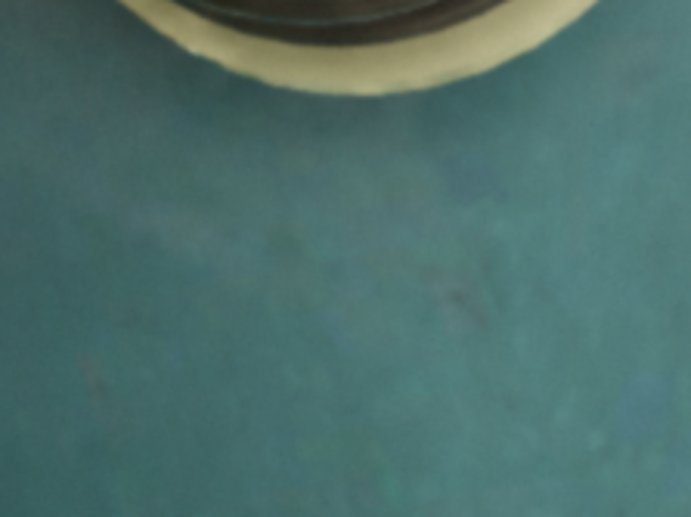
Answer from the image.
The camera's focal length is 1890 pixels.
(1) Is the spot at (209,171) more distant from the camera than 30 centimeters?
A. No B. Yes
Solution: A. No
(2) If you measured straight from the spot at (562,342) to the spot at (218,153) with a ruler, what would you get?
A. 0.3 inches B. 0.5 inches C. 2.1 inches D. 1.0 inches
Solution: C. 2.1 inches
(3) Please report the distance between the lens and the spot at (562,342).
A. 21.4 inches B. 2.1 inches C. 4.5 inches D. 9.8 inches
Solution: D. 9.8 inches
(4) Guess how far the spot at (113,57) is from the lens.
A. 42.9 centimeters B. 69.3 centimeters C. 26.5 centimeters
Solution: C. 26.5 centimeters
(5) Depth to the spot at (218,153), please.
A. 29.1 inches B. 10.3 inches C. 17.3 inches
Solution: B. 10.3 inches
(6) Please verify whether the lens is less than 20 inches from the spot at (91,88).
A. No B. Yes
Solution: B. Yes
